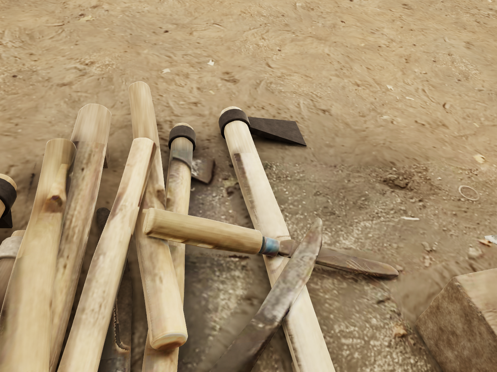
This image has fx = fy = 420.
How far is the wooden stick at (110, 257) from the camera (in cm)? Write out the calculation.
True span ≈ 3.6 cm
Endpoints: (94, 252), (126, 262)
Span in pixels = sqrt((126 - 94)^2 + (262 - 252)^2) = 34 px
Depth = focal length * true span / span in pixels = 420 * 3.6 / 34 = 44.5 cm
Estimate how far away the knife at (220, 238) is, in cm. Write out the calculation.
True span ≈ 3.3 cm
Endpoints: (218, 249), (224, 222)
Span in pixels = sqrt((224 - 218)^2 + (249 - 222)^2) = 28 px
Depth = focal length * true span / span in pixels = 420 * 3.3 / 28 = 49.5 cm
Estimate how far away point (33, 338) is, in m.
0.385
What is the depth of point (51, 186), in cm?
49.8
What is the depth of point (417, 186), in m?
0.746
